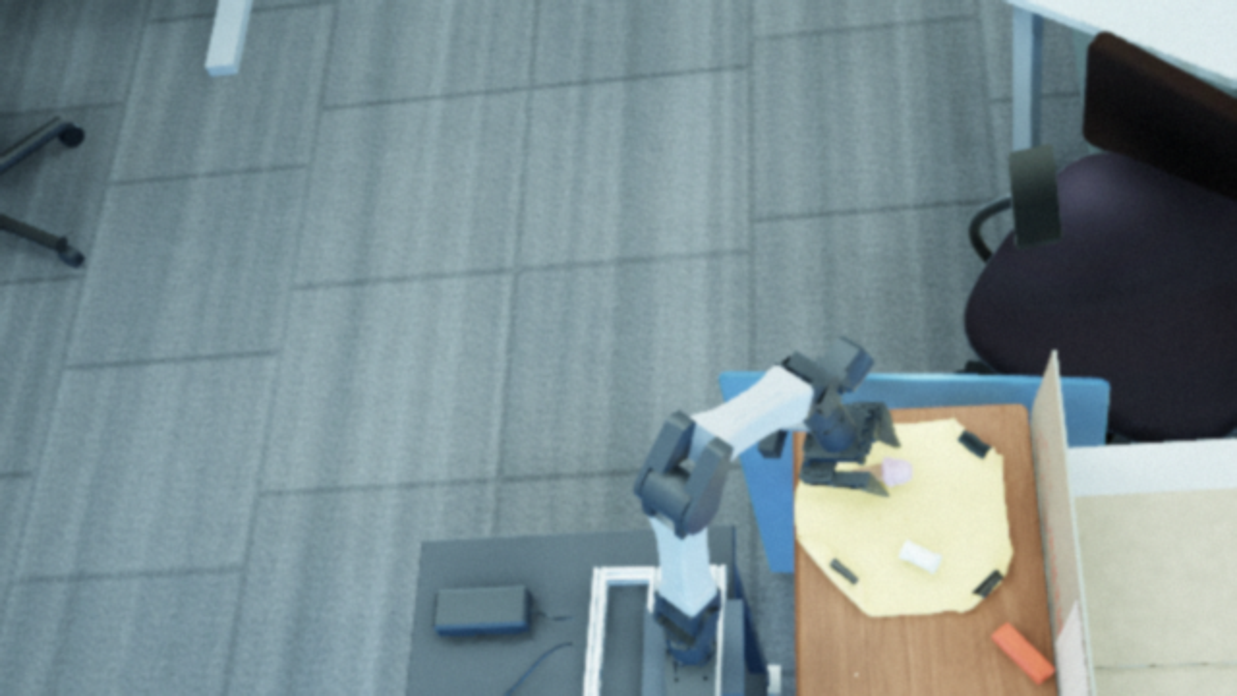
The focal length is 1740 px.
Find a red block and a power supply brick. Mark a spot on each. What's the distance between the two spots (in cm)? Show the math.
Red block: pixel (1017, 652), depth ≈ 228.8 cm
Power supply brick: pixel (505, 615), depth ≈ 250.4 cm
Gap across the image ≈ 68.7 cm
Depth gap = 250.4 − 228.8 = 21.6 cm
Distance = √(gap across the image² + depth gap²) = √(68.7² + 21.6²) = 72.0 cm
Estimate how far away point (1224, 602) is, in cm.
226.0
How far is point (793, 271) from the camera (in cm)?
354.1
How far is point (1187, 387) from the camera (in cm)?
274.7
